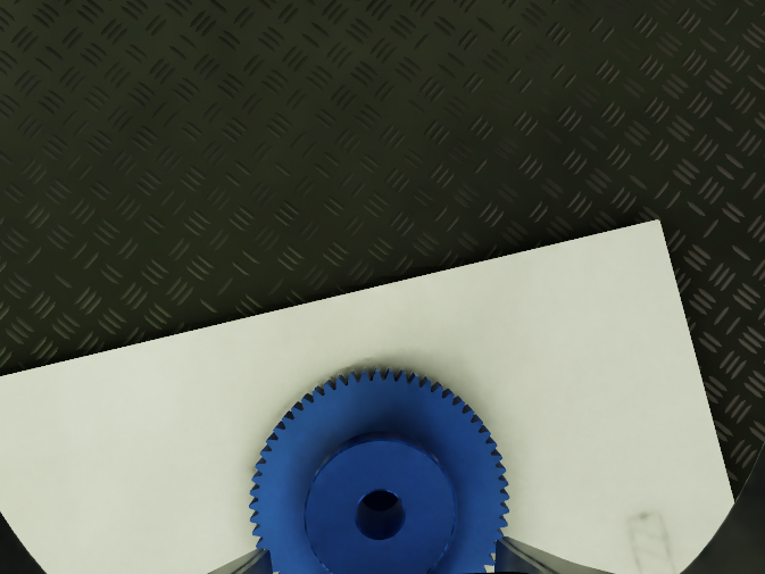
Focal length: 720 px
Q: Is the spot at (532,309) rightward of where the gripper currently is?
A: Yes.
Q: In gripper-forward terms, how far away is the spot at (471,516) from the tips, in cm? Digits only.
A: 1.8
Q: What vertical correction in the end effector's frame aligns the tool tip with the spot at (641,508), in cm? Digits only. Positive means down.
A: 1.4
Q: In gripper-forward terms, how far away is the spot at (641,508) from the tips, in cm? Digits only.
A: 2.5
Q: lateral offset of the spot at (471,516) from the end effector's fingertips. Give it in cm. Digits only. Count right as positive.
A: 2.1
